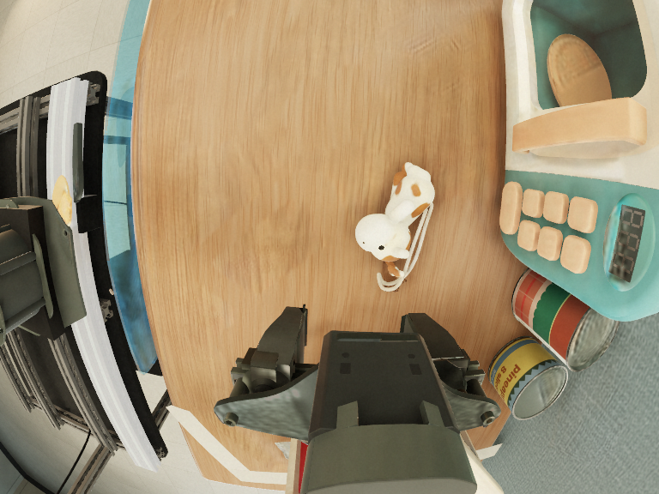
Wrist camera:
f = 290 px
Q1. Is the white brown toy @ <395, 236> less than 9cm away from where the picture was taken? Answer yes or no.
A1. no

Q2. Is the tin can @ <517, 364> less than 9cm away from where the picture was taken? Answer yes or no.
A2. no

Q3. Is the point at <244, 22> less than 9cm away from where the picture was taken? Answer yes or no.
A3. no

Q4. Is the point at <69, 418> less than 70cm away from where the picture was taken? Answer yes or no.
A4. yes

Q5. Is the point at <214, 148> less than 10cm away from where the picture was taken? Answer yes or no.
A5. no

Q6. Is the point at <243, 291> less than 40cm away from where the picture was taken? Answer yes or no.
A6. yes

